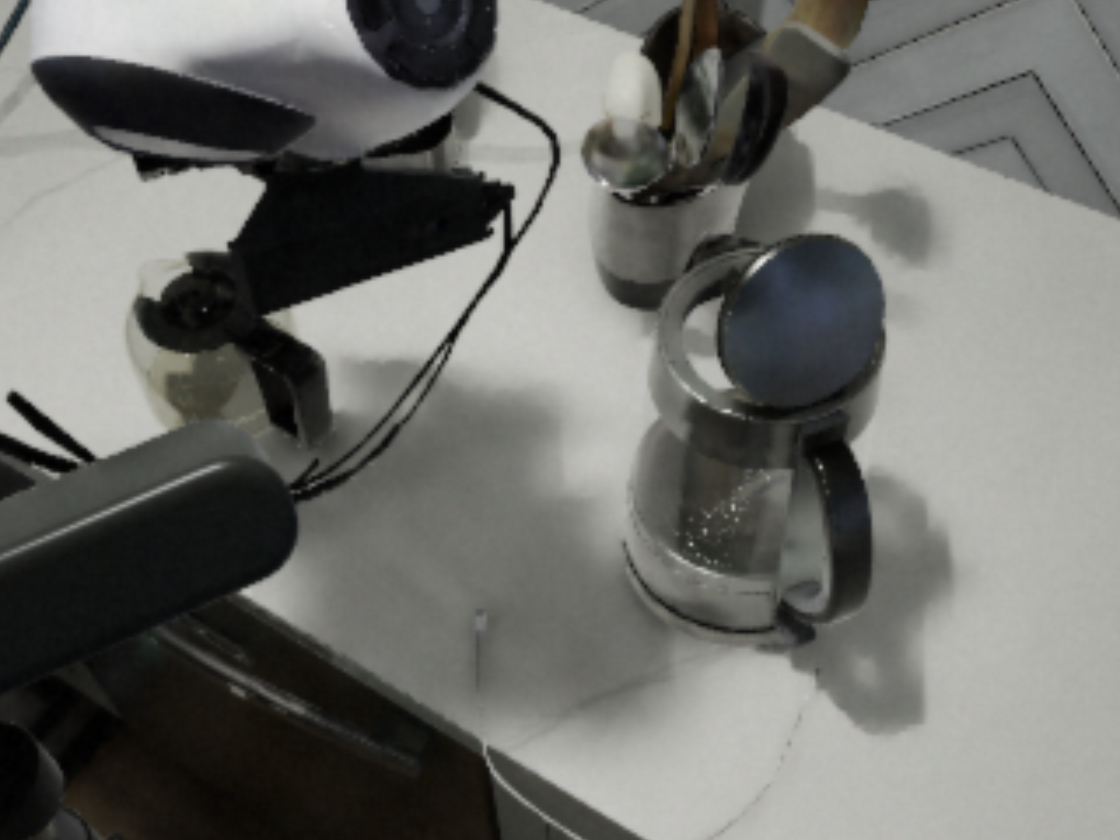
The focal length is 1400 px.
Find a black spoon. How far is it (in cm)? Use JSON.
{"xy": [775, 103], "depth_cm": 76.7}
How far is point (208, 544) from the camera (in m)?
0.299
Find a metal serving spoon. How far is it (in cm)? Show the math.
Location: (635, 148)
Endpoints: (595, 126), (654, 185)
Size in the image = sqrt((654 - 595)^2 + (185 - 126)^2) = 83 px
Real size ≈ 5.3 cm
Depth = focal length * real size / size in the image = 1400 * 5.3 / 83 = 89.4 cm
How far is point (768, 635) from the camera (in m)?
0.920
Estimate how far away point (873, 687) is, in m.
0.912
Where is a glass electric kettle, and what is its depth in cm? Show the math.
Location: (705, 488)
Endpoints: (637, 430), (870, 444)
Size in the image = sqrt((870 - 637)^2 + (444 - 430)^2) = 233 px
Real size ≈ 13.5 cm
Depth = focal length * real size / size in the image = 1400 * 13.5 / 233 = 81.1 cm
